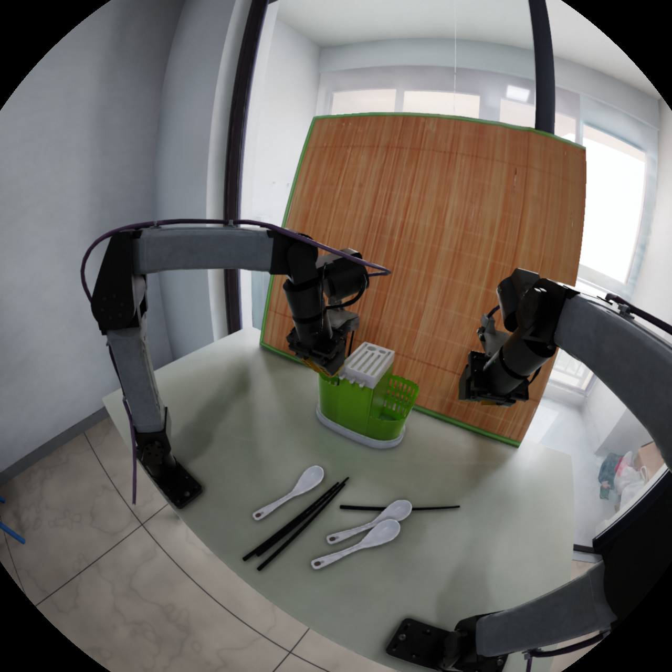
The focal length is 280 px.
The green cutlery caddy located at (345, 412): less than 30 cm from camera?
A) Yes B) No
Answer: B) No
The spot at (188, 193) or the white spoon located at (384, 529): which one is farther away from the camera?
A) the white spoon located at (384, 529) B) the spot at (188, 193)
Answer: B) the spot at (188, 193)
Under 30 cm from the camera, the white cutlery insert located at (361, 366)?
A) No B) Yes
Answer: A) No
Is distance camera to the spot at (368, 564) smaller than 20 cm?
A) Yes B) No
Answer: B) No
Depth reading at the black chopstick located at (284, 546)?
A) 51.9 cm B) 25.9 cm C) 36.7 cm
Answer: C) 36.7 cm
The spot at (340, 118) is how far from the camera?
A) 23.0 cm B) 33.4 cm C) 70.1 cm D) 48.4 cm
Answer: C) 70.1 cm
